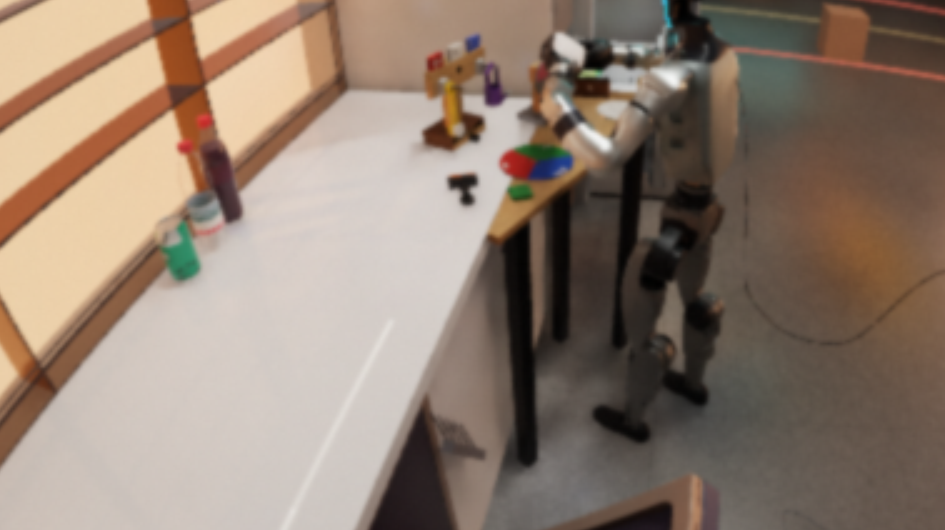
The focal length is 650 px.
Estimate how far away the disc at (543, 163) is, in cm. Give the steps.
True size ~ 15.9 cm
Edge pixels: (500, 163), (572, 163)
Size in pixels = 572 - 500 = 72 px
Distance = focal length * true size / size in pixels = 650 * 15.9 / 72 = 143.5 cm
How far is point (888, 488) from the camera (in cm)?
162.8
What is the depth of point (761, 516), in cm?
159.6
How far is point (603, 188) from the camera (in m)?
2.909
